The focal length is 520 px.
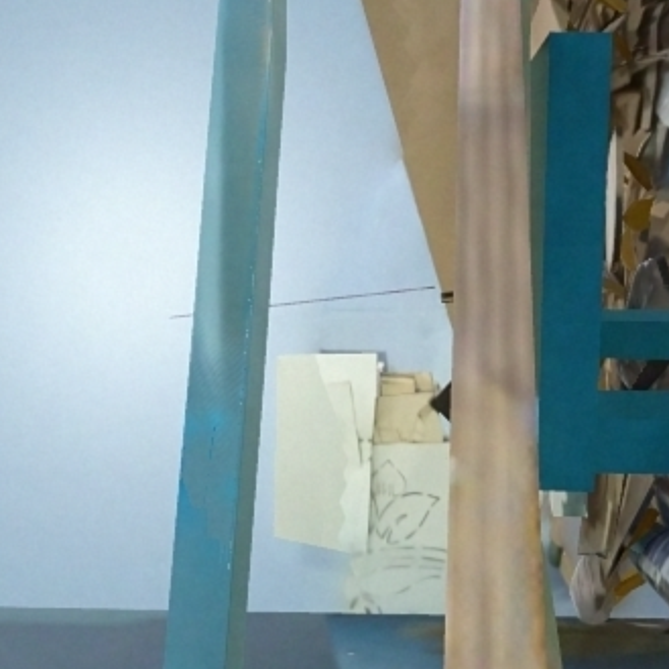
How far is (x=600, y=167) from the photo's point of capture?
0.883ft

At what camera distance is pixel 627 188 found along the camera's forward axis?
1.070m

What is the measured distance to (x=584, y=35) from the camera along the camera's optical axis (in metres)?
0.264

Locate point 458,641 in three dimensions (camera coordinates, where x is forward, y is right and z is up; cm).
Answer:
(9.2, 2.3, -5.5)

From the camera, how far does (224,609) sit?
447 millimetres

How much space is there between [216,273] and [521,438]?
15.33 inches

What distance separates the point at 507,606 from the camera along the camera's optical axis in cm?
9.2

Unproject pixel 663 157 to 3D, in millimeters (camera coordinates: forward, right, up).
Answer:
(968, 699, 377)

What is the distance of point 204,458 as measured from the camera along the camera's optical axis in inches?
17.99

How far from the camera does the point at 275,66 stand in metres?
0.478

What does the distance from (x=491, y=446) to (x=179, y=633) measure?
433mm

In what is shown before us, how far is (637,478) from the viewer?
3.578 feet

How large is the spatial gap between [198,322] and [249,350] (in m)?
0.047

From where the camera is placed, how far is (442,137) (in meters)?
1.595

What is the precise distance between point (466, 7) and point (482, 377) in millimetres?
116

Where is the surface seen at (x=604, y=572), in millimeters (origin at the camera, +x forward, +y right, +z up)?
(1149, 655, -575)
